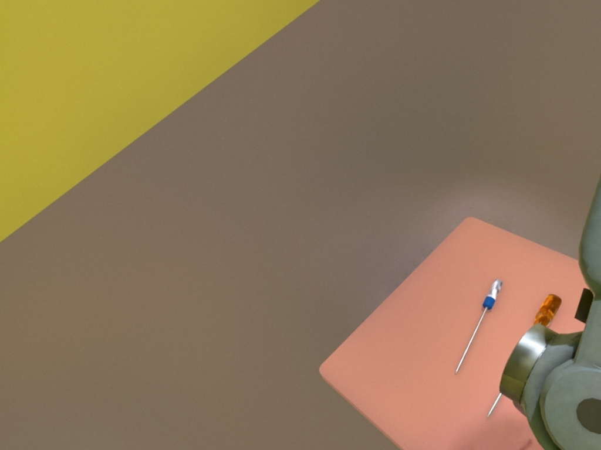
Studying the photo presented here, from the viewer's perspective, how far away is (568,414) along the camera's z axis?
0.266 metres

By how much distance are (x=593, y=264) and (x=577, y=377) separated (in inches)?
2.61

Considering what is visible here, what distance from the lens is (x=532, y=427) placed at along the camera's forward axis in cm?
29.5

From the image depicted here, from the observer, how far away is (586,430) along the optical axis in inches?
10.18

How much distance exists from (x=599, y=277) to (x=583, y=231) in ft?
0.100

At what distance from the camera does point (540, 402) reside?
0.930 feet

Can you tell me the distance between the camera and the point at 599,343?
26.4 centimetres

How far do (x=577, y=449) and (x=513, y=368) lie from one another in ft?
0.190

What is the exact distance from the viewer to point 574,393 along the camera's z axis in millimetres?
265

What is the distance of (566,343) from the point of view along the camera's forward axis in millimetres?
290

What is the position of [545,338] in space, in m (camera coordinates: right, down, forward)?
(0.165, 0.076, 0.308)

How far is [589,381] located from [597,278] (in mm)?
59

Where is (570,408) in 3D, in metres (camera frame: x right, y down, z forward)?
(0.156, 0.106, 0.266)

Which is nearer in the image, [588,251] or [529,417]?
[588,251]

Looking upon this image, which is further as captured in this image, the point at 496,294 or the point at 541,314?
the point at 496,294

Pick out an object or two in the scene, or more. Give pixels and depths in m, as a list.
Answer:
- silver handled screwdriver [493, 292]: 0.760 m
- orange handled screwdriver [547, 316]: 0.698 m

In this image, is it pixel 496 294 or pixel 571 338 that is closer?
pixel 571 338

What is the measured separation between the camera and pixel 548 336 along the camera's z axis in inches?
12.20
